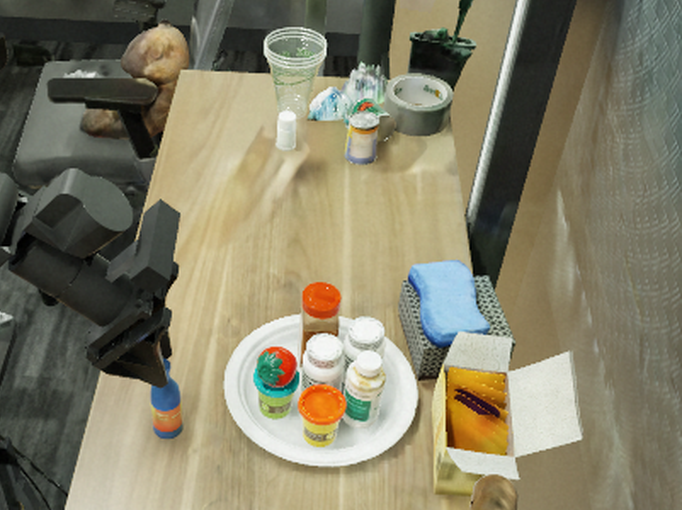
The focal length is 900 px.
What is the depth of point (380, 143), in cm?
139.3
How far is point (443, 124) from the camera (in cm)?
140.9
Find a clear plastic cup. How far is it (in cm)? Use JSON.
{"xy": [278, 43], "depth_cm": 140.3}
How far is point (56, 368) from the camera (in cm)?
243.9
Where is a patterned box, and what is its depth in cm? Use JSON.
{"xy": [420, 354], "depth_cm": 102.4}
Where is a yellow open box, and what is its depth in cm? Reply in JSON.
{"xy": [533, 405], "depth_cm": 91.2}
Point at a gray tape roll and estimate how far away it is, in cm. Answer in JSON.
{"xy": [431, 113], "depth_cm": 137.7}
